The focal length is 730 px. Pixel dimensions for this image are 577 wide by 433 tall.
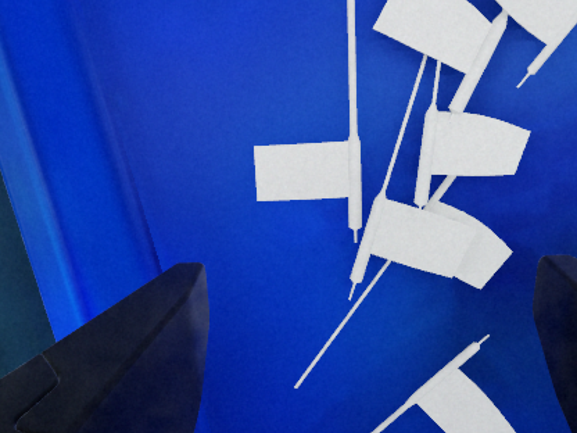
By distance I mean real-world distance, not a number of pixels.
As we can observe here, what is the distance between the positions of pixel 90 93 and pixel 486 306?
12.8 centimetres

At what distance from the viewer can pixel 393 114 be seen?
8.10 inches

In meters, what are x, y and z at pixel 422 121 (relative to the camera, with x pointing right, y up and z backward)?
(0.038, 0.027, -0.206)

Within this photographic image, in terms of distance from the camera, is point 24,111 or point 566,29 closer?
point 24,111

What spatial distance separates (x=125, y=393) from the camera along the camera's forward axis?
0.07 m

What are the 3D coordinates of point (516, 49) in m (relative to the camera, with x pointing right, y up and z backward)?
(0.063, 0.046, -0.203)

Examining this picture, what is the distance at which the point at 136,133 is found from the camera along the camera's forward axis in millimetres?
208

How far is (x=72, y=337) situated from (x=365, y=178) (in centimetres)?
13.7

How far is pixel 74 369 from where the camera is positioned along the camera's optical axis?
73 millimetres

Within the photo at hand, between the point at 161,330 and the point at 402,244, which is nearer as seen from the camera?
the point at 161,330

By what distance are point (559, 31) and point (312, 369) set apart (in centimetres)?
11.7

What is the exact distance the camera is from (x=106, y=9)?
205 mm

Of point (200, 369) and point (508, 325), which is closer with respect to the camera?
point (200, 369)

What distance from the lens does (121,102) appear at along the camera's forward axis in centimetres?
20.8

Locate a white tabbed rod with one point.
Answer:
(386, 222)

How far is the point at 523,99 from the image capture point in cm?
20.4

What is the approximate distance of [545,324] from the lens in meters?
0.10
